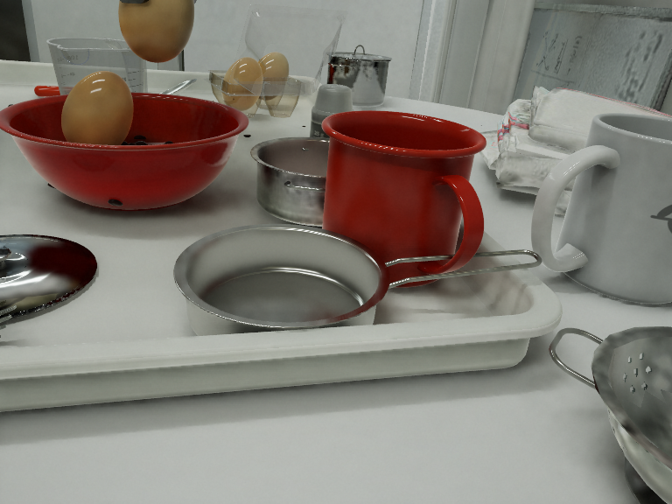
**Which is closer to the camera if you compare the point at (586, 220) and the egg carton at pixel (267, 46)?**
point at (586, 220)

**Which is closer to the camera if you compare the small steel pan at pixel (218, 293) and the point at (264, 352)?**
point at (264, 352)

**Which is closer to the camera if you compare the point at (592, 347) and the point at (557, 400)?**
point at (557, 400)

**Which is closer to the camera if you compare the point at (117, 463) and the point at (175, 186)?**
point at (117, 463)

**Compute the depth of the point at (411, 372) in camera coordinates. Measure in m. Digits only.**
0.232

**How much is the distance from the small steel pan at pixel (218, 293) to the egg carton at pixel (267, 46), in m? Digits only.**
0.321

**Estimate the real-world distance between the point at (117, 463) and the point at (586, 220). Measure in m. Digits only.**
0.278

